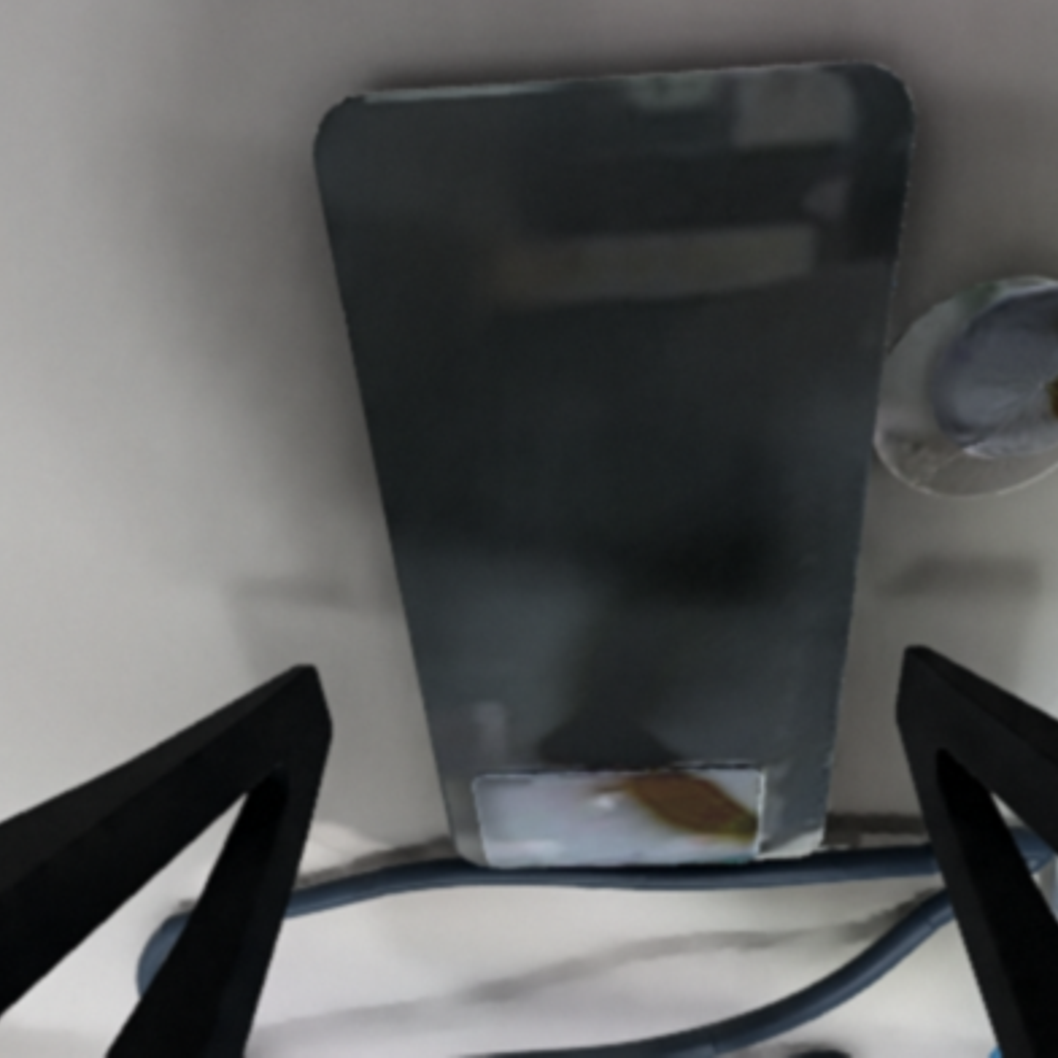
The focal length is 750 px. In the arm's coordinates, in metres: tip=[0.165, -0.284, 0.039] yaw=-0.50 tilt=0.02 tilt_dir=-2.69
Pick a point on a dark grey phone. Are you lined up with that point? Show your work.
Dark grey phone: at (654, 535)
Going straight down, the gripper lands at: (609, 638)
Error right in the picture ≈ 0.008 m
Error up in the picture ≈ 0.020 m
Picture right, in the arm's axes = (cos(yaw), sin(yaw)) = (cos(-0.50), sin(-0.50)) = (0.878, -0.479)
Picture up, in the arm's axes = (-sin(yaw), cos(yaw)) = (0.479, 0.878)
Move = error right · picture right + error up · picture up = 0.008 · (0.878, -0.479) + 0.020 · (0.479, 0.878) = (0.017, 0.014) m
New position = tip + move = (0.165, -0.284) + (0.017, 0.014) = (0.182, -0.270) m
Length of the move = √(0.017² + 0.014²) = 0.022 m
Lined up (within 0.02 m)? 0.022 ≥ 0.02, so no
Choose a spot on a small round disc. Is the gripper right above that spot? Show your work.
Small round disc: at (994, 427)
Going straight down, the gripper lands at: (609, 638)
Error right in the picture ≈ 0.055 m
Error up in the picture ≈ 0.038 m
Picture right, in the arm's axes = (cos(yaw), sin(yaw)) = (cos(-0.50), sin(-0.50)) = (0.878, -0.479)
Picture up, in the arm's axes = (-sin(yaw), cos(yaw)) = (0.479, 0.878)
Move = error right · picture right + error up · picture up = 0.055 · (0.878, -0.479) + 0.038 · (0.479, 0.878) = (0.066, 0.007) m
New position = tip + move = (0.165, -0.284) + (0.066, 0.007) = (0.231, -0.277) m
Length of the move = √(0.066² + 0.007²) = 0.066 m
Lined up (within 0.02 m)? 0.066 ≥ 0.02, so no
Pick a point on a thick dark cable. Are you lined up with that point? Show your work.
Thick dark cable: at (398, 881)
Going straight down, the gripper lands at: (609, 638)
Error right in the picture ≈ -0.048 m
Error up in the picture ≈ -0.065 m
Picture right, in the arm's axes = (cos(yaw), sin(yaw)) = (cos(-0.50), sin(-0.50)) = (0.878, -0.479)
Picture up, in the arm's axes = (-sin(yaw), cos(yaw)) = (0.479, 0.878)
Move = error right · picture right + error up · picture up = -0.048 · (0.878, -0.479) + (-0.065) · (0.479, 0.878) = (-0.073, -0.034) m
New position = tip + move = (0.165, -0.284) + (-0.073, -0.034) = (0.092, -0.318) m
Length of the move = √((-0.073)² + (-0.034)²) = 0.081 m
Lined up (within 0.02 m)? 0.081 ≥ 0.02, so no
